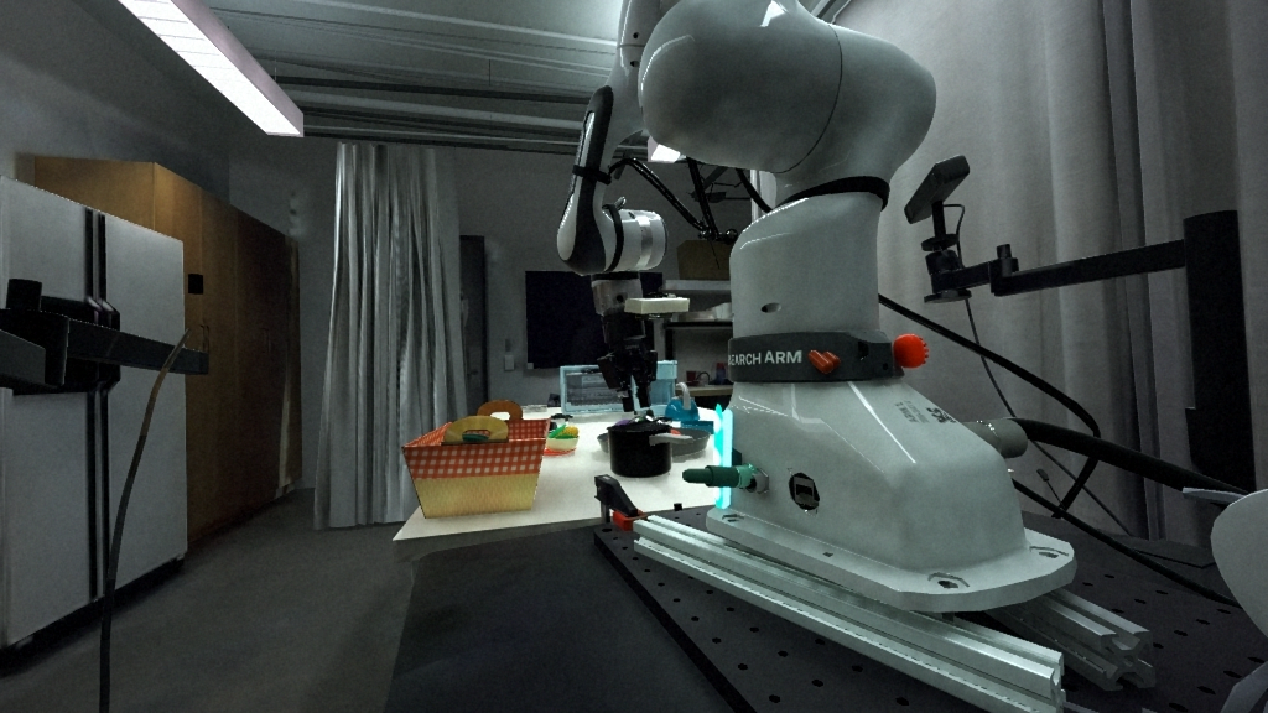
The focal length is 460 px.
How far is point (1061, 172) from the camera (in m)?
1.111
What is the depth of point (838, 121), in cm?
34.1
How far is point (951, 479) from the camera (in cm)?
24.8
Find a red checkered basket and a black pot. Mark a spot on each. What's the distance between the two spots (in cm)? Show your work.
Red checkered basket: at (440, 489), depth ≈ 59.1 cm
Black pot: at (656, 459), depth ≈ 76.9 cm
Offset in the image plane ≈ 28.6 cm
Depth offset = 76.9 - 59.1 = 17.8 cm
Straight-line distance = √(offset in the image plane² + depth offset²) = √(28.6² + 17.8²) = 33.7 cm
